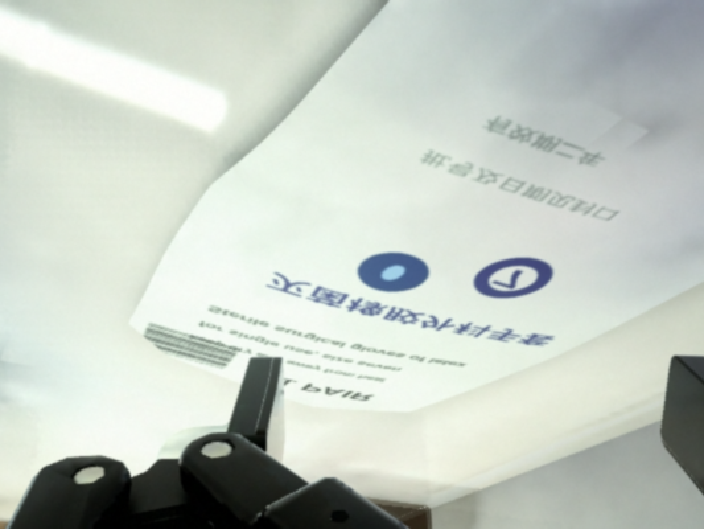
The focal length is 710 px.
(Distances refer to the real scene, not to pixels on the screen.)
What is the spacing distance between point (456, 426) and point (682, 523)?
0.10 metres

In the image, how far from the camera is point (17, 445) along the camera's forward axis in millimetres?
348

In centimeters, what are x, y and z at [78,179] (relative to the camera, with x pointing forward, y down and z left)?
(18.1, -2.2, 7.0)

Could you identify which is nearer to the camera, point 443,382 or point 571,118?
point 571,118

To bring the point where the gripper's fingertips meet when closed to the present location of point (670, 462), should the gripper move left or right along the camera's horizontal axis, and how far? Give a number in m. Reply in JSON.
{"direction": "right", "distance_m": 0.117}

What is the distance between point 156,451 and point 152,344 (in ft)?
0.40

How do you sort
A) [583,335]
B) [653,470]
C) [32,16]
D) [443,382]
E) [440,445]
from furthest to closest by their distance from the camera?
[440,445] > [653,470] > [443,382] > [583,335] > [32,16]

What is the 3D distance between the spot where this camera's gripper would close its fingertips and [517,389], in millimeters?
139

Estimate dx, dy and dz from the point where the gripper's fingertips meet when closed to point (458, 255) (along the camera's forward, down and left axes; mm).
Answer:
(23, -28, -2)

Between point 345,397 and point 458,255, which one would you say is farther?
point 345,397

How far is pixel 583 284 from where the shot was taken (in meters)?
0.21

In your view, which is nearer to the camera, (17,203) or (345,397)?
(17,203)

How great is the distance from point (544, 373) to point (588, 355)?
21 millimetres

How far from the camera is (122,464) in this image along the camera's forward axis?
108 mm

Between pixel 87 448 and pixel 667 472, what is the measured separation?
0.28 metres

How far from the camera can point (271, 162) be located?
16.5 centimetres

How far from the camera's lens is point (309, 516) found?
9.0 centimetres

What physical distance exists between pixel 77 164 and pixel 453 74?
9.6 cm

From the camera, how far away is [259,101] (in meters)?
0.16

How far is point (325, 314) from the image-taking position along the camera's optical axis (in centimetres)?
22.2

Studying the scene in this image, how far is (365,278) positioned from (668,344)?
5.25 inches

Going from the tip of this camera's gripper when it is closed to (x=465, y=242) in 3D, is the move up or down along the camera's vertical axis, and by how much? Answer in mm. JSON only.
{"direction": "up", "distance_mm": 32}

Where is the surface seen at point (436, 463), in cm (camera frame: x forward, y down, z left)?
(38.4, 10.7, -4.5)

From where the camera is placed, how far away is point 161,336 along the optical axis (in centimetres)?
24.3

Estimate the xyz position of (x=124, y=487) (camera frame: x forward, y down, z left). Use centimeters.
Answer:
(10.4, 3.3, 3.3)

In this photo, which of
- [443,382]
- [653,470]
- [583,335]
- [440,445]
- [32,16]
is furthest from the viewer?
[440,445]

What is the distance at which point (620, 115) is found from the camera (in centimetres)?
15.1
